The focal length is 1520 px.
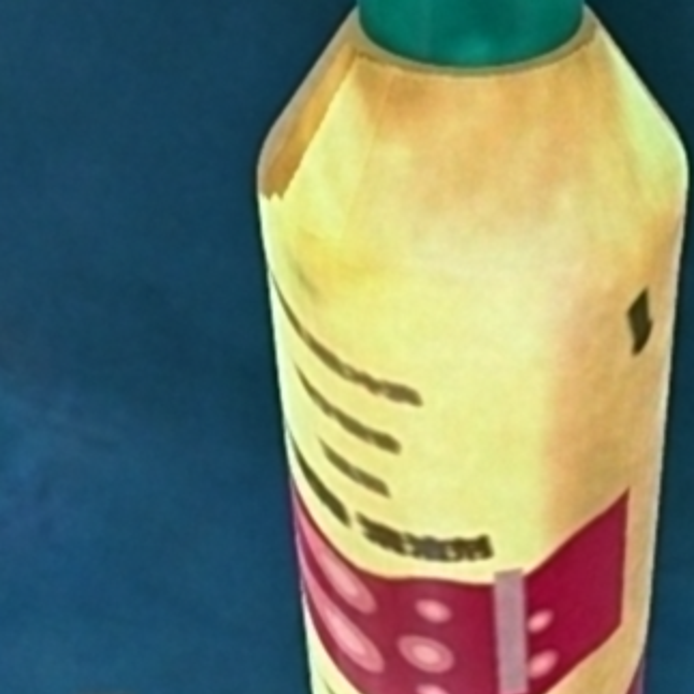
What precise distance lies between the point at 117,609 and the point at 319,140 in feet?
0.480

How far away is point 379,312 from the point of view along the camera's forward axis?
0.619 ft

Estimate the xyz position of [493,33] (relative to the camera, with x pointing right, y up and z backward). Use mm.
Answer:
(17, 37, -178)

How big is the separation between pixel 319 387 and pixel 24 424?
9.2 centimetres

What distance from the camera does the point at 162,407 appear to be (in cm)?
27.5

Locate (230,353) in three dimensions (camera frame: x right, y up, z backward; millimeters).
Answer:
(-20, -1, -266)

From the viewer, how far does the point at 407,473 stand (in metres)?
0.204

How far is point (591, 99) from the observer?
7.28 inches

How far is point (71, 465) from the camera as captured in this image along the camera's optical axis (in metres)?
0.285

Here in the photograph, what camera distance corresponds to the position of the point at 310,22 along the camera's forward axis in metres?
0.227

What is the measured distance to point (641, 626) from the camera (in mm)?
242

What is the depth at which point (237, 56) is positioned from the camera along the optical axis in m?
0.231

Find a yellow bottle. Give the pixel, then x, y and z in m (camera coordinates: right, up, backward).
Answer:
[536,405], at (0.024, -0.007, -0.195)

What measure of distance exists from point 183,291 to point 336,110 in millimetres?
77
